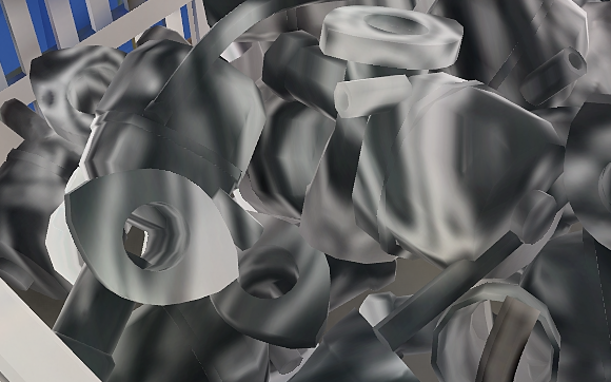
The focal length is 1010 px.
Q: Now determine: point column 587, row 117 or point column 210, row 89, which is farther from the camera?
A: point column 210, row 89
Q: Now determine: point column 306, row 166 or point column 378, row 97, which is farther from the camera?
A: point column 306, row 166
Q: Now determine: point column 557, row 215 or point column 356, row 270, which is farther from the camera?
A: point column 356, row 270
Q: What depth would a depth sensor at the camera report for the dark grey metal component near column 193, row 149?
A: ~28.7 cm
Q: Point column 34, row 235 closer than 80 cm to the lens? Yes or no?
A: yes
